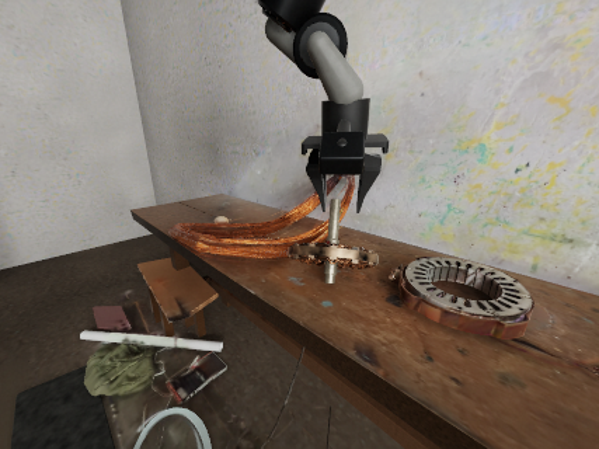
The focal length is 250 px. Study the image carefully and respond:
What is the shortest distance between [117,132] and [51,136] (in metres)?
0.354

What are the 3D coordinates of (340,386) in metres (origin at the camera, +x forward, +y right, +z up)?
(0.614, 0.093, -0.388)

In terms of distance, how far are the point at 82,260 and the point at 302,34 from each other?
1928 millimetres

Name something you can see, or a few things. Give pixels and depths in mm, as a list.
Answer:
- copper wound motor stator [326,250]: 336 mm
- white pipe [126,338]: 887 mm
- pale flat strip [202,434]: 600 mm
- grey stator core ring [415,282]: 357 mm
- flat pink rectangular sheet [114,315]: 1027 mm
- olive green cloth [104,366]: 761 mm

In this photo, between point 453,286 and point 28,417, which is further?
point 28,417

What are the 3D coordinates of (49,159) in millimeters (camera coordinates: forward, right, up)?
(1444, -1538, 397)

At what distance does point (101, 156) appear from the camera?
163.0cm

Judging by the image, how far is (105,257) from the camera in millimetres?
1565

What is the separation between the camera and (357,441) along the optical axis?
64.2 cm

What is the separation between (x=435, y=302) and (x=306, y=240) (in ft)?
0.909

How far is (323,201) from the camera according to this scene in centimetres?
35.7

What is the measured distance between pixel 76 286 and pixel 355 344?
1571 millimetres

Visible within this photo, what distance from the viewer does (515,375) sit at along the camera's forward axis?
0.837ft

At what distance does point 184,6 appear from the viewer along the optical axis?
1053 millimetres

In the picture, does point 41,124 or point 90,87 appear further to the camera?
point 90,87

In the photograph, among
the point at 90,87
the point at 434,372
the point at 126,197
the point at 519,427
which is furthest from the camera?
the point at 126,197

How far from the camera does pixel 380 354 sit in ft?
0.886

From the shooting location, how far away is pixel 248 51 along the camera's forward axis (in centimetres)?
84.9
